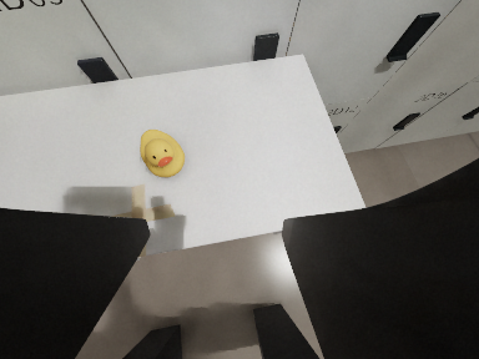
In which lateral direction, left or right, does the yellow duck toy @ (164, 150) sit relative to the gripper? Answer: left
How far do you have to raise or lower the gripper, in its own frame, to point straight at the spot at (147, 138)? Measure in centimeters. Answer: down 2.4
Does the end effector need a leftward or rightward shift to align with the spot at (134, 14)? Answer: left
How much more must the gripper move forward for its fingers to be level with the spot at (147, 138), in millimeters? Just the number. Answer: 253
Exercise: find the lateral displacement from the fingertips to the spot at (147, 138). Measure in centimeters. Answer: left 14.9
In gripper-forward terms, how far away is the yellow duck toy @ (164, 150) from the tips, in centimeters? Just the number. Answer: 20.9
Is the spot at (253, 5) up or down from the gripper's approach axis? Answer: up
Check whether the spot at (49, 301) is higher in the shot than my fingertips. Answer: no
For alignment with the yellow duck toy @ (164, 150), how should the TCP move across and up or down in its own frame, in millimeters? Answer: left 106 and down 29
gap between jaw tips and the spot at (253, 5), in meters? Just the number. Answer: 0.438
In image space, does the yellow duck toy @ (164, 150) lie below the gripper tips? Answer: no
